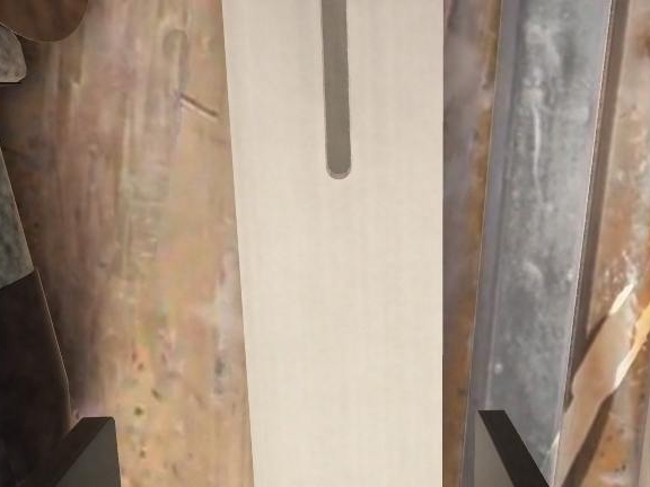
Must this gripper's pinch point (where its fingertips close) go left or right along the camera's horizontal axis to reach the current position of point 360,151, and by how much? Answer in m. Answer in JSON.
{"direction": "right", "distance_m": 0.020}

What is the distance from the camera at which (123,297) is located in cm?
30.3

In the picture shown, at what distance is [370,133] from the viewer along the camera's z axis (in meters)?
0.236

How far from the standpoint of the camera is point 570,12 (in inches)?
10.46

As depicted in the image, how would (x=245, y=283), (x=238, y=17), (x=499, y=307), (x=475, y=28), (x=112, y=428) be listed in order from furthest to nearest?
(x=499, y=307)
(x=475, y=28)
(x=245, y=283)
(x=238, y=17)
(x=112, y=428)

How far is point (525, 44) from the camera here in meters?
0.269

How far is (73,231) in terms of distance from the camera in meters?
0.297

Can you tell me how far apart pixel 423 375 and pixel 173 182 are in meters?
0.145

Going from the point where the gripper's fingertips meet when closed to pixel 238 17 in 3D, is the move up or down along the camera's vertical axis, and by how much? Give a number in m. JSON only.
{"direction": "up", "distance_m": 0.131}

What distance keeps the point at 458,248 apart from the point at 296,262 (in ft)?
0.295

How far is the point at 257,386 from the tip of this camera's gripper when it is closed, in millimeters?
101

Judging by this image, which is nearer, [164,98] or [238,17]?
[238,17]

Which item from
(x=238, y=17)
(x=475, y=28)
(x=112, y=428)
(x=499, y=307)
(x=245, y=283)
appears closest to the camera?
(x=112, y=428)

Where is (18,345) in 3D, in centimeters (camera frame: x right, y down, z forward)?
(-12.8, 4.3, 26.5)

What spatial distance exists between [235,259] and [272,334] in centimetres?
5.8

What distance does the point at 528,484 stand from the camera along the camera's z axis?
0.112 m

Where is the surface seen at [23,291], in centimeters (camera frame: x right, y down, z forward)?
(-12.9, 2.1, 27.1)

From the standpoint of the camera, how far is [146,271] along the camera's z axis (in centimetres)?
30.0

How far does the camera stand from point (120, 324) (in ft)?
1.004

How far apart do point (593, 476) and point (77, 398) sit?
0.888 feet

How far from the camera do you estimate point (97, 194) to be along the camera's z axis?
0.293 metres

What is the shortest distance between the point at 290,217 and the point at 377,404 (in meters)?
0.088

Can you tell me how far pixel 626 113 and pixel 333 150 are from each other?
14.1cm

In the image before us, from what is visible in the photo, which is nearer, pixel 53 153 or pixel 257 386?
pixel 257 386

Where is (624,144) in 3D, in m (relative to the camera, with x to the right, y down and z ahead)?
(0.143, -0.047, 0.281)

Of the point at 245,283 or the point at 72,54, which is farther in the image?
the point at 72,54

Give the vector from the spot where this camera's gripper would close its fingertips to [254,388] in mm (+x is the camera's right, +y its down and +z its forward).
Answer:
(-23, 14, 98)
